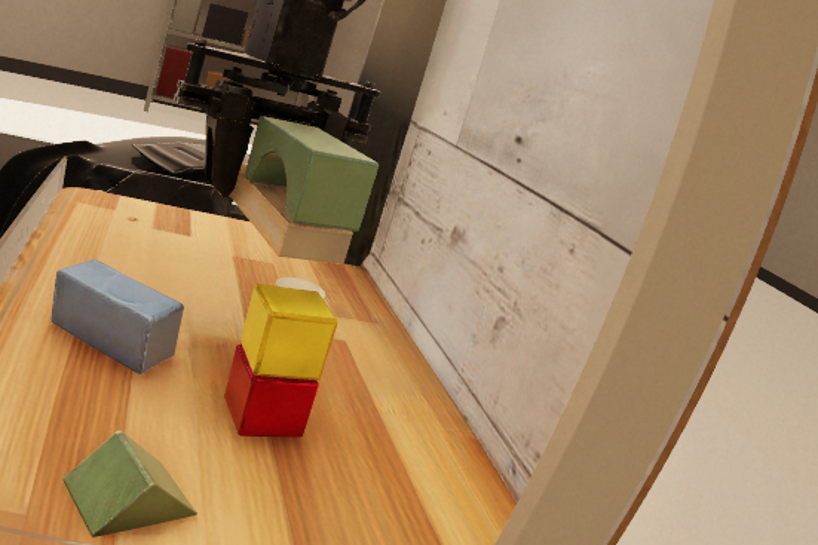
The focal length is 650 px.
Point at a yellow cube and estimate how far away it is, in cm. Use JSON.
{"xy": [272, 328], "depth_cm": 25.0}
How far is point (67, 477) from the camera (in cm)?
20.1
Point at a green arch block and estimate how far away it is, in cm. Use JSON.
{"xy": [345, 178], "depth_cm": 24.9}
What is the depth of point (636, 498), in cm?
19.4
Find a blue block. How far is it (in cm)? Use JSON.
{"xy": [118, 308], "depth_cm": 27.9}
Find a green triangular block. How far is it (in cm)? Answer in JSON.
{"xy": [143, 492], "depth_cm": 18.8}
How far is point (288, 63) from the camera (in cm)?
29.5
